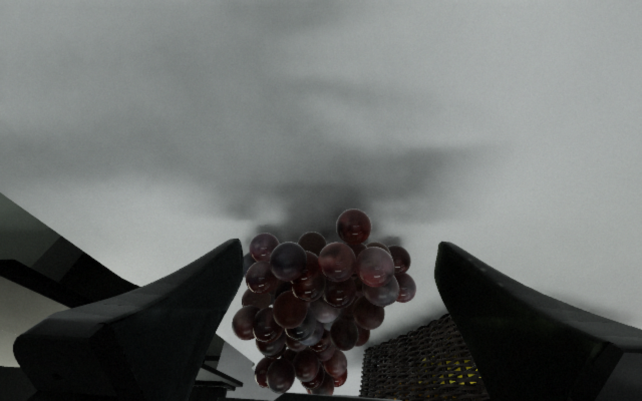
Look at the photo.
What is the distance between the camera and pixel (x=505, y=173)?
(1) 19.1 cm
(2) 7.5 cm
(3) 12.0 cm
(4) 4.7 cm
(3)
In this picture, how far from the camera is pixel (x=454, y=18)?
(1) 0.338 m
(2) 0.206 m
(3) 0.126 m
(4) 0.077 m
(4)
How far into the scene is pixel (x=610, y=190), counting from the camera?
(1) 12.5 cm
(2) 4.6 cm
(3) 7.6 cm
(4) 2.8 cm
(1)
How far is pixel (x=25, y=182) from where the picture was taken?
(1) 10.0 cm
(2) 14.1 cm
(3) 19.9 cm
(2)
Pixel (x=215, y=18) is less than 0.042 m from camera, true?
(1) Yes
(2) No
(2)
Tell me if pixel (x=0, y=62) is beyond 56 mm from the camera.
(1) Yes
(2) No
(1)
